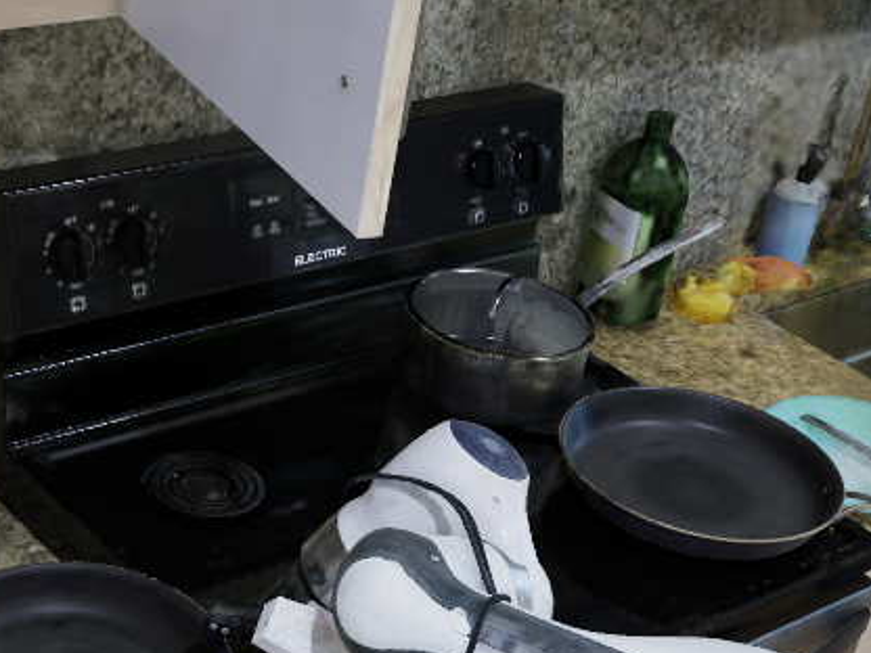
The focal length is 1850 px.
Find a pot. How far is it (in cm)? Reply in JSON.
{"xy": [501, 390], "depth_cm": 203.2}
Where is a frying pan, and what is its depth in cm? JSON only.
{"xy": [742, 494], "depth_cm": 201.1}
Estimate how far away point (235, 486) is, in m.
1.94
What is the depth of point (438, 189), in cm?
210.3
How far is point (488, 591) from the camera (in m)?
1.26
